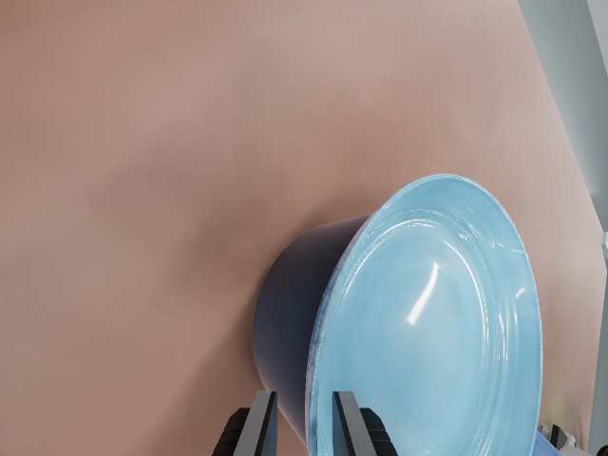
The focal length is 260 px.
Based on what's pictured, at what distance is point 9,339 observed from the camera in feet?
0.414

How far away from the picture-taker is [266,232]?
0.201m

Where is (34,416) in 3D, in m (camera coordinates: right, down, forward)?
(-0.133, 0.093, 0.129)

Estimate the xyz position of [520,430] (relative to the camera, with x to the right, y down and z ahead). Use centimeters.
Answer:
(14.4, 13.5, 17.3)

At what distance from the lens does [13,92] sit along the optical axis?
13.3cm

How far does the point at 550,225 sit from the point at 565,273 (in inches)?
4.81

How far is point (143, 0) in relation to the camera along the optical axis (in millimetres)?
167

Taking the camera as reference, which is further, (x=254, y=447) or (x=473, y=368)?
(x=473, y=368)

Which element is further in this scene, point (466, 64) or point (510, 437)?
point (466, 64)

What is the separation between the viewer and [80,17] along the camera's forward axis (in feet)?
0.488

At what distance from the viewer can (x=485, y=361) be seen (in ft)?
0.628

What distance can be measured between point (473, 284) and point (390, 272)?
9.1 centimetres

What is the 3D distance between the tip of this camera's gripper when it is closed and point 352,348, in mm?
49

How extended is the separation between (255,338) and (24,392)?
115 mm

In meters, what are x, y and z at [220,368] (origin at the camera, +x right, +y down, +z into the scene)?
(-0.056, 0.095, 0.176)

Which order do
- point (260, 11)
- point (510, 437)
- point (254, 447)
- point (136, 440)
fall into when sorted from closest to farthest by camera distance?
point (254, 447)
point (136, 440)
point (510, 437)
point (260, 11)

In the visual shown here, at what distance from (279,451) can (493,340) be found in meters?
0.180

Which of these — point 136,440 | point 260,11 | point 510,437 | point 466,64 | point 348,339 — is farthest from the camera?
point 466,64

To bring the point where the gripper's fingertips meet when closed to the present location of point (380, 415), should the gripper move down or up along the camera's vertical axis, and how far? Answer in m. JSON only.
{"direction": "down", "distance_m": 0.029}

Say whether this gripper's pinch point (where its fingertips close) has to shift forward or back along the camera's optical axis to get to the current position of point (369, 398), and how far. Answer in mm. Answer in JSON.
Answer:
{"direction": "forward", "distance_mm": 45}

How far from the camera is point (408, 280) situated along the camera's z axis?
0.494ft

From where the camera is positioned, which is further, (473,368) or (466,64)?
(466,64)

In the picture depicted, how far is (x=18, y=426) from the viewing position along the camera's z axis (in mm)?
126

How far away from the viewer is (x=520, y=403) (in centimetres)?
18.1

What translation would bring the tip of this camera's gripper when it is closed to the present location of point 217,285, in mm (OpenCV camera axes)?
(-60, -27, 94)

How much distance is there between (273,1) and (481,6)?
0.417 m

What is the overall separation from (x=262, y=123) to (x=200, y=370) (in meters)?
0.181
